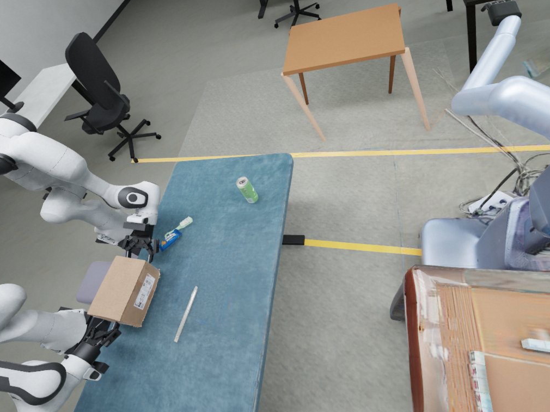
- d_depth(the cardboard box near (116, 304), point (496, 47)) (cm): 15.5
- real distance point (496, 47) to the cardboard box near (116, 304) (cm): 154.0
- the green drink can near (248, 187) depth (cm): 119.6
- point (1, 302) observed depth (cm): 90.8
